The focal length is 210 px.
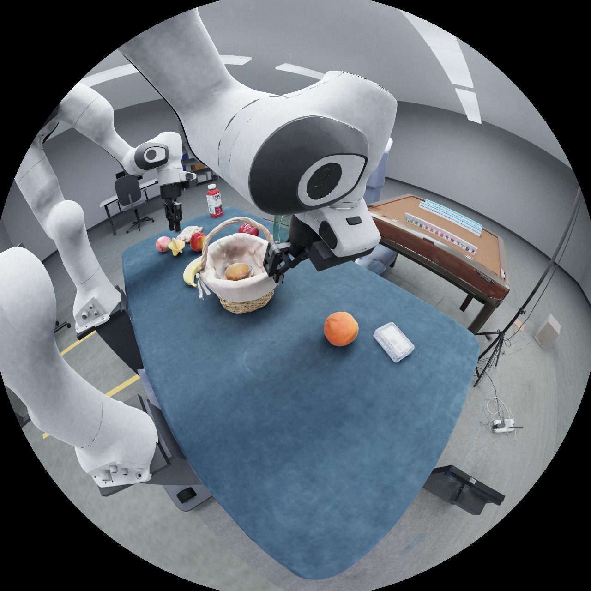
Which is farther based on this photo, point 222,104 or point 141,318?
point 141,318

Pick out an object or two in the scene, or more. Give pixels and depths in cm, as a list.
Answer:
- cloth lined basket [228, 249]: 57.9 cm
- clear plastic box [388, 337]: 44.0 cm
- red drink bottle [214, 201]: 96.7 cm
- black equipment [447, 479]: 46.4 cm
- orange fruit [341, 328]: 41.1 cm

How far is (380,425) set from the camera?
0.317 meters

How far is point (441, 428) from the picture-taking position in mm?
289

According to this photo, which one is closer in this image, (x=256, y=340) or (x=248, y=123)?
(x=248, y=123)

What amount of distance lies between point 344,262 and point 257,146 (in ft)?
0.608

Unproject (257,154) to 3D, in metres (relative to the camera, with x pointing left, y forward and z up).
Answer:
(0.023, 0.104, 0.083)

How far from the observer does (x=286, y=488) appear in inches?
9.39

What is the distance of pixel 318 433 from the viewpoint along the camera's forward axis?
1.027 feet

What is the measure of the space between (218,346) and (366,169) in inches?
17.42

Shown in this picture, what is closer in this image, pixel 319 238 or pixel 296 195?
pixel 296 195

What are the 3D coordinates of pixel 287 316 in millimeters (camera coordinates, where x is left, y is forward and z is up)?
(19, 519, -53)

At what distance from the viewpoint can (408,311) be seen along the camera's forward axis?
1.738 feet

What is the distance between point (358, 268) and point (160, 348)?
24.90 inches

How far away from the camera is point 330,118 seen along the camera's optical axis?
0.341 feet

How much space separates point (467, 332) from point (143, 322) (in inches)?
37.04

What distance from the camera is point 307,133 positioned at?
3.87 inches

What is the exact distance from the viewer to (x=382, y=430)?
0.309 metres
